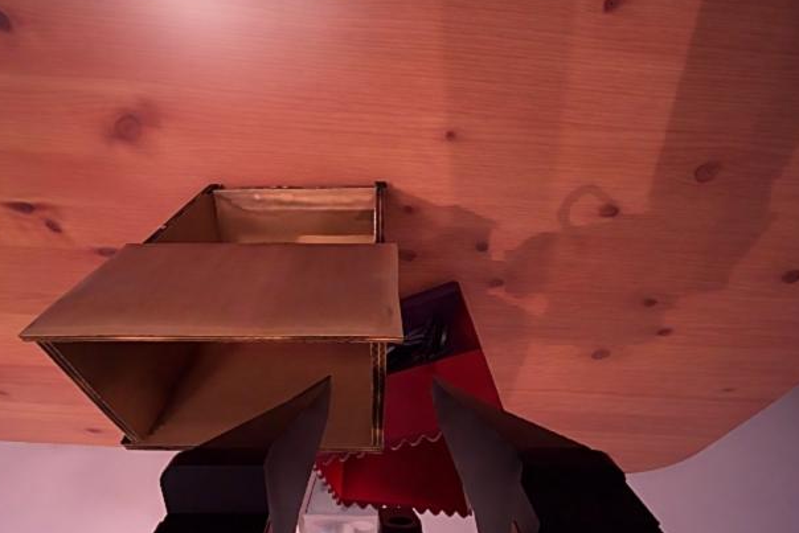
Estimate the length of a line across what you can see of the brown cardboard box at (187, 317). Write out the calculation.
True size ≈ 15.7 cm
Endpoints: (38, 317), (400, 317)
Size in pixels = 400 − 38 = 362 px
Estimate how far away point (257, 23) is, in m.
0.212
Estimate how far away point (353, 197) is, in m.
0.270
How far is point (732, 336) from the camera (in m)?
0.386
